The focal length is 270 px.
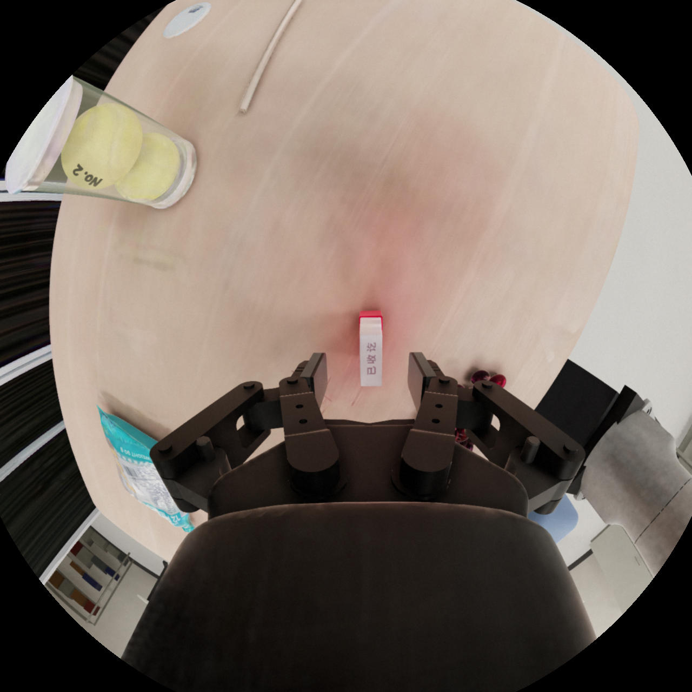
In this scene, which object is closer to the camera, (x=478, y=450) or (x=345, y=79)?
(x=345, y=79)

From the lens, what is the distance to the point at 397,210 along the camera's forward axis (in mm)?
187

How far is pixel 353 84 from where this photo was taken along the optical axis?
0.150 metres

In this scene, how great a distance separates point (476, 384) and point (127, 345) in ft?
1.158

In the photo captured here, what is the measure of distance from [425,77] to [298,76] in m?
0.113

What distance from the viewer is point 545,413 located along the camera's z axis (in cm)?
34.5

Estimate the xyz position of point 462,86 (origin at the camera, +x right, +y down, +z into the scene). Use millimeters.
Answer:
(104, -232, 139)

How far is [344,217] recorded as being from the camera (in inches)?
7.56

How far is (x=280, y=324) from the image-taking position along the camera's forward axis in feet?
0.735

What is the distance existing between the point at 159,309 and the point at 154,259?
0.172 ft

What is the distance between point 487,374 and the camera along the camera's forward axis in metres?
0.208

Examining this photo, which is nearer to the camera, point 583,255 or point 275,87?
point 275,87

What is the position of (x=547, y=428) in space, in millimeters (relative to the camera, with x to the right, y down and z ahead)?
(67, 27, 67)

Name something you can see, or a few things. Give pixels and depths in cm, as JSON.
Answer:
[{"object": "white stamp", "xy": [371, 374], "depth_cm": 16.1}, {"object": "clear tennis ball can", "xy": [161, 158], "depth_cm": 13.0}]

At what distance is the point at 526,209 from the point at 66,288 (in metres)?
0.580

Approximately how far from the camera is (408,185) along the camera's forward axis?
0.179 m

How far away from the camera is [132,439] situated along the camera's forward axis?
0.858 ft

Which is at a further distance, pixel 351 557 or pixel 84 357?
pixel 84 357
